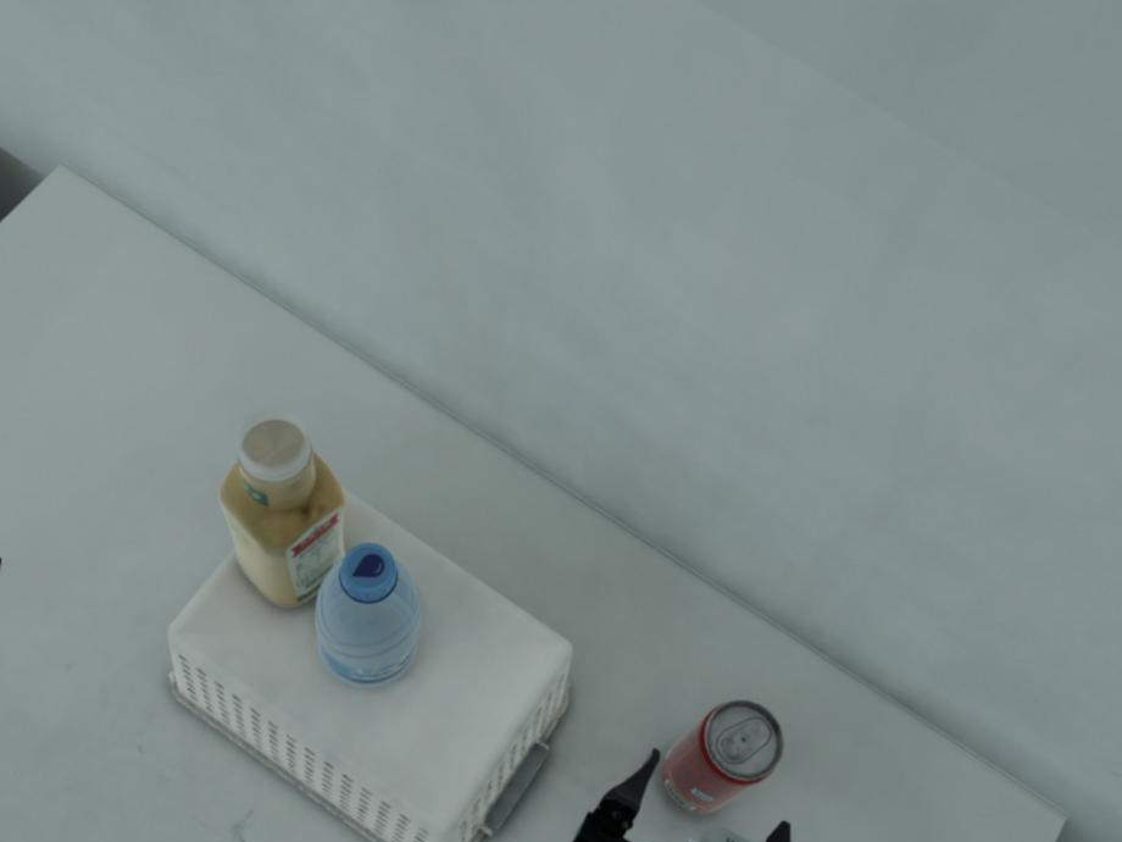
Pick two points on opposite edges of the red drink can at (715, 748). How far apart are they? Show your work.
Physical size ~ 5.8 cm
Endpoints: (698, 722), (744, 791)
Size in the image = sqrt((744 - 698)**2 + (791 - 722)**2) = 83 px
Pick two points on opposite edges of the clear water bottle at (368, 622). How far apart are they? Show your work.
Physical size ~ 6.2 cm
Endpoints: (316, 621), (419, 623)
Size in the image = sqrt((419 - 316)**2 + (623 - 621)**2) = 103 px
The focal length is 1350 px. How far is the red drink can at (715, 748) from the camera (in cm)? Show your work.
Depth = focal length * physical size / size in the image = 1350 * 5.8 / 83 = 94.3 cm
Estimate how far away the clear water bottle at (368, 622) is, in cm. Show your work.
Depth = focal length * physical size / size in the image = 1350 * 6.2 / 103 = 81.3 cm
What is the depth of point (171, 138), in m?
1.022
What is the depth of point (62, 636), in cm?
102.7
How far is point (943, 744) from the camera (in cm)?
106.5
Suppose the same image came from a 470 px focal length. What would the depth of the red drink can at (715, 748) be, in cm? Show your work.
Depth = focal length * physical size / size in the image = 470 * 5.8 / 83 = 32.8 cm
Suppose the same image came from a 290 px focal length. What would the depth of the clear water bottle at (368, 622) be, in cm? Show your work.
Depth = focal length * physical size / size in the image = 290 * 6.2 / 103 = 17.5 cm
